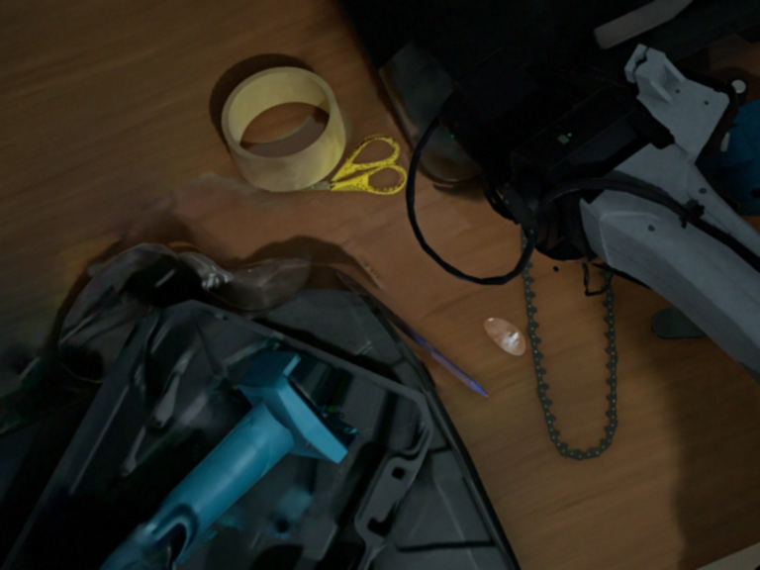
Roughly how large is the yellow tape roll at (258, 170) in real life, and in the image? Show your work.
Real span ≈ 9.6 cm
Opposite edges: (264, 70), (303, 187)
Apparent span = sqrt((303 - 264)^2 + (187 - 70)^2) = 123 px
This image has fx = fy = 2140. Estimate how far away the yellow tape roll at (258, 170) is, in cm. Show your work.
Depth = focal length * real span / apparent span = 2140 * 9.6 / 123 = 167.0 cm
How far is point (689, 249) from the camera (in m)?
1.086
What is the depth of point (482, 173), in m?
1.216
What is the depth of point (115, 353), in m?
1.546
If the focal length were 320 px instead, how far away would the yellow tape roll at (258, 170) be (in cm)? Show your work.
Depth = focal length * real span / apparent span = 320 * 9.6 / 123 = 25.0 cm
